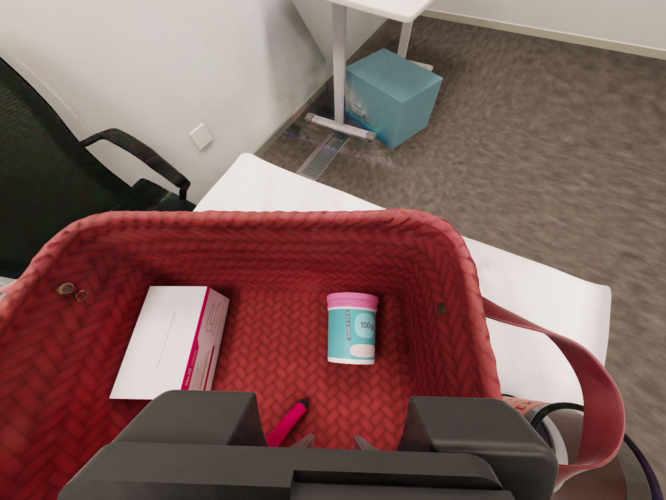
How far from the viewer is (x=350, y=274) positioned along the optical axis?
0.30 metres

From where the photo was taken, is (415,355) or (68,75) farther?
(68,75)

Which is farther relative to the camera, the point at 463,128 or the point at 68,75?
the point at 463,128

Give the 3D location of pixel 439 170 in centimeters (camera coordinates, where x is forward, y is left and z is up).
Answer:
(139.5, -63.5, 47.5)

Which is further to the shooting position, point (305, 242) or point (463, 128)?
point (463, 128)

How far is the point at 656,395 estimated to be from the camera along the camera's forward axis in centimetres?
86.3

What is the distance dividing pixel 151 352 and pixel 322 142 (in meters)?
1.53

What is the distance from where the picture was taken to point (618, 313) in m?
0.99

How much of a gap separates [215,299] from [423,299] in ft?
0.86

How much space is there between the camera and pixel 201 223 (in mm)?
223

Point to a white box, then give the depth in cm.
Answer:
[182,360], 26.0 cm

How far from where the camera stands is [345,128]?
5.014 ft

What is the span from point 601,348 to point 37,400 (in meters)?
0.63

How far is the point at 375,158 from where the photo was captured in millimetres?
1461

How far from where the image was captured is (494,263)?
364mm

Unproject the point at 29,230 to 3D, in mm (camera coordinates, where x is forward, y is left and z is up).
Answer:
(633, 818, 51)

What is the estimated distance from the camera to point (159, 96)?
907 millimetres

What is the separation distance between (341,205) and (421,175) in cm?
114.1
